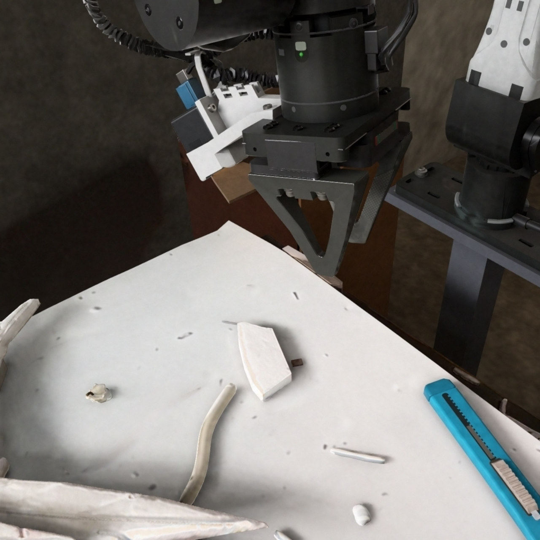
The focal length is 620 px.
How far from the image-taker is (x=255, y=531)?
39.7 centimetres

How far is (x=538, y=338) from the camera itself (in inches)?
48.22

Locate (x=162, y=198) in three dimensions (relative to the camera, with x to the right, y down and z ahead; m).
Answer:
(-0.199, -0.131, 1.149)

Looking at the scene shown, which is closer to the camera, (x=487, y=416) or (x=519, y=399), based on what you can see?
(x=487, y=416)

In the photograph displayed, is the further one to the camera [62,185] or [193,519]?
[62,185]

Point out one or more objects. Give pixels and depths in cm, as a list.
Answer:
- beige curved strip (214, 417): 45.5 cm
- white offcut block (259, 340): 50.9 cm
- blue utility knife (488, 448): 42.3 cm
- small cream scrap (102, 393): 48.0 cm

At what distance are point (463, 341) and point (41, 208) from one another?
679 millimetres

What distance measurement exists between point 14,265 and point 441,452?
2.645 feet

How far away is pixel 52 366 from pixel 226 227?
0.226 metres

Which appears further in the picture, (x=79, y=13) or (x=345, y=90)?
(x=79, y=13)

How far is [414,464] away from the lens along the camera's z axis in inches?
16.84

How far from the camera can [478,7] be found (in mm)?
1482

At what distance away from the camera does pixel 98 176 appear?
103.8cm

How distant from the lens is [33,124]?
3.030 ft

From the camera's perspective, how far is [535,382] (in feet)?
3.751

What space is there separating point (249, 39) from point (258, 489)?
29.2 cm

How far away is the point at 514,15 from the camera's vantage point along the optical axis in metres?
0.480

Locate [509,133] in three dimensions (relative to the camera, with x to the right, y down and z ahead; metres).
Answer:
(0.198, -0.113, 0.513)
